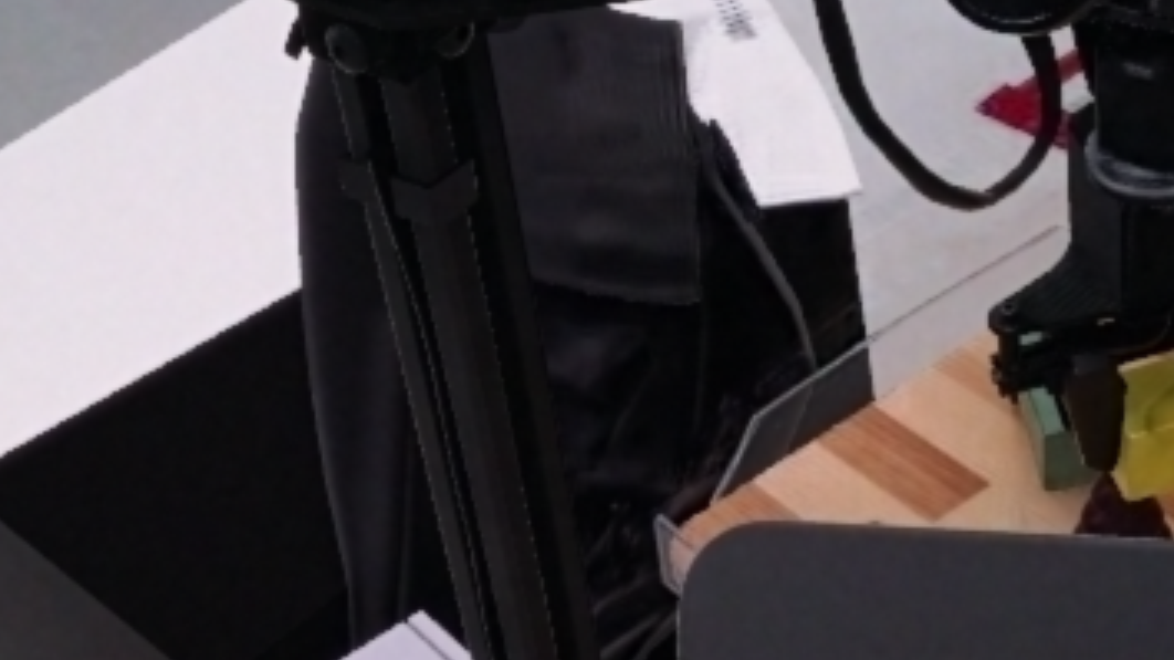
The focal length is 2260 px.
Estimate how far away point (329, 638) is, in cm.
92.7
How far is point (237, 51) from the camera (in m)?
1.24
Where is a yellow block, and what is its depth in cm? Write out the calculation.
Pixel: (1159, 459)
Edge pixels: (1164, 358), (1164, 494)
Size in the image = 494 - 358 = 136 px
Physical size ≈ 4.2 cm
Distance = focal length · physical size / size in the image = 2260 · 4.2 / 136 = 69.8 cm
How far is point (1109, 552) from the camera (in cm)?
27.2
